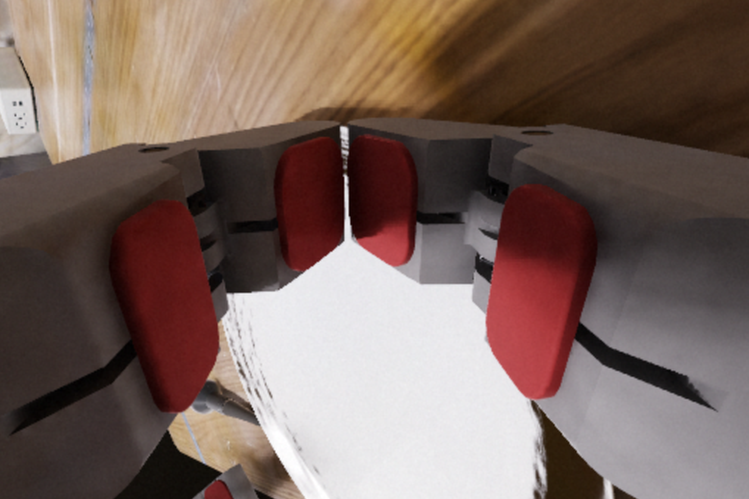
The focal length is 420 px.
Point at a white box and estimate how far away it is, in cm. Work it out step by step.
Pixel: (18, 90)
Edge pixels: (1, 47), (24, 133)
Size in pixels = √((24 − 1)² + (133 − 47)²) = 89 px
True size ≈ 14.7 cm
Depth = focal length × true size / size in pixels = 420 × 14.7 / 89 = 69.4 cm
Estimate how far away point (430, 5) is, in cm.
12.6
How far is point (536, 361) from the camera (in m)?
0.061
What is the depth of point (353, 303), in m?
0.203
